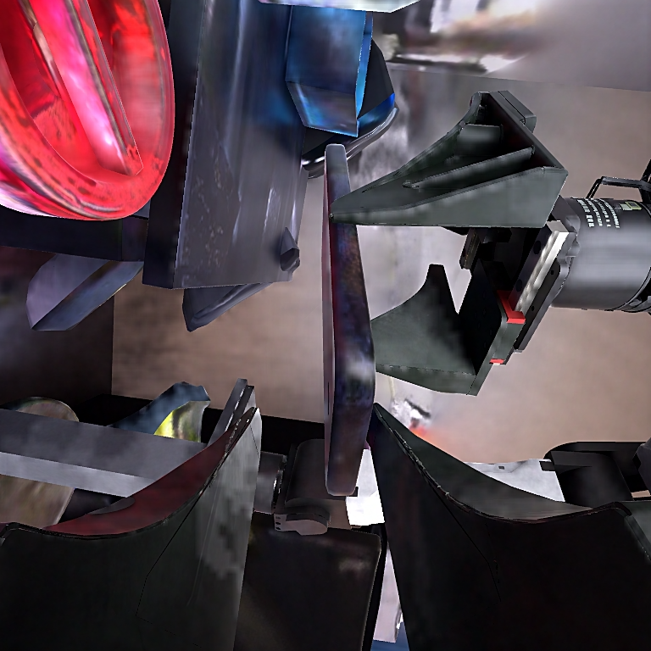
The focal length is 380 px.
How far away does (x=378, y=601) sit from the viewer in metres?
1.053

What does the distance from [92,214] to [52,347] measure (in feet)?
4.384

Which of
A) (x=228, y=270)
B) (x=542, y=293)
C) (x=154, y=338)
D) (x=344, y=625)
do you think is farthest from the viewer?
(x=154, y=338)

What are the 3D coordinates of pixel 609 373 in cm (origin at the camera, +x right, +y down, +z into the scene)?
(106.3, 17.9, 142.4)

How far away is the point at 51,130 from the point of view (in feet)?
0.699

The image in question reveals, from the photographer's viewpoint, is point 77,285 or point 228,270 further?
point 77,285

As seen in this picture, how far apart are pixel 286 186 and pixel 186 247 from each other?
430 mm

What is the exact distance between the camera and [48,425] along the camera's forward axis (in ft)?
1.459

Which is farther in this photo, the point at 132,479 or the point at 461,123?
the point at 132,479

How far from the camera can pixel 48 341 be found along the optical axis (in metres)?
1.270

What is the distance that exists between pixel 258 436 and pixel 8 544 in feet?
0.355

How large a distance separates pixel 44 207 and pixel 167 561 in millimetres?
216

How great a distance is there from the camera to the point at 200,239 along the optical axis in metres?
0.395

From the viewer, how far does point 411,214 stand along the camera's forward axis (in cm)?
13.8

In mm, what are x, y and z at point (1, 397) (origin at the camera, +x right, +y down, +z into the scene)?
(-960, 212, 1125)

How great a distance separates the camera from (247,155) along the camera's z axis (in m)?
0.488

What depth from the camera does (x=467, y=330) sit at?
218 millimetres

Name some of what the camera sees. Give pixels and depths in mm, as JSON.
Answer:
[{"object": "dark grey smartphone", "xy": [353, 353], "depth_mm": 98}, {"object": "blue open box", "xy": [315, 47], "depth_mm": 572}]
